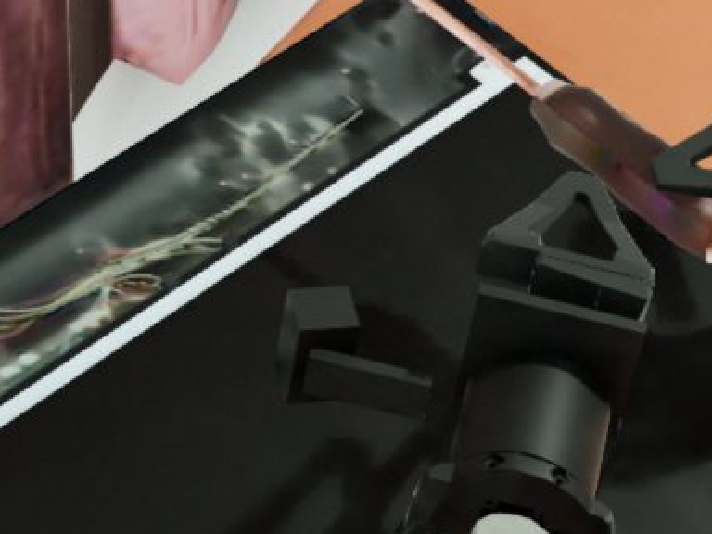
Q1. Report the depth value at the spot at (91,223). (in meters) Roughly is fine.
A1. approximately 1.4 meters

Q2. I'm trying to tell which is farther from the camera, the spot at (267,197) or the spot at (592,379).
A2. the spot at (267,197)

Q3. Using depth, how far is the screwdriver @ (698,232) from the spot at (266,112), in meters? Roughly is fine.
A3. approximately 0.3 meters

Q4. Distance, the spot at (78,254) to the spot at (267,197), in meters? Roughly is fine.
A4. approximately 0.1 meters

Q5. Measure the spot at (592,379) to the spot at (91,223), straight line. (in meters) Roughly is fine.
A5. approximately 0.3 meters

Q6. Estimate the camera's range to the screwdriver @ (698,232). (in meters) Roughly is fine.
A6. approximately 1.2 meters

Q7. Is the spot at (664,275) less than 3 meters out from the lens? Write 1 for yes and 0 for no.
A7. 1

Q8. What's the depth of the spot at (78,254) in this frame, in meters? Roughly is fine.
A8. approximately 1.4 meters

